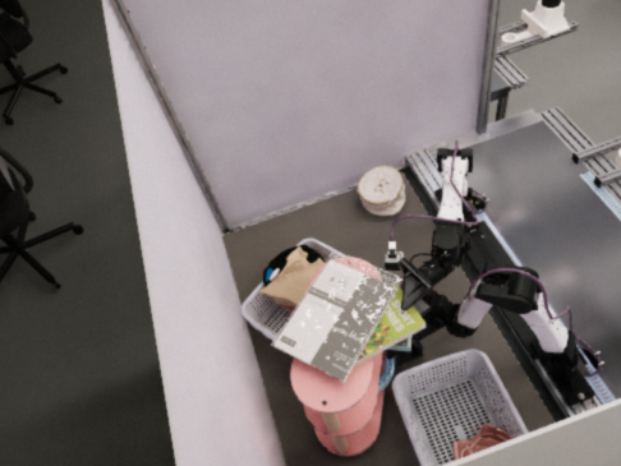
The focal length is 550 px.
How far are the black cloth seen at (279, 264) and the cream bag seen at (386, 197) from each other?
[A] 44 cm
[B] 87 cm
Answer:
A
please estimate depth for the cream bag seen at (386, 197)
[A] 185 cm
[B] 397 cm
Answer:
A
More than 220 cm between the camera and the grey basket seen at (401, 388)?
[A] Yes
[B] No
Answer:
B
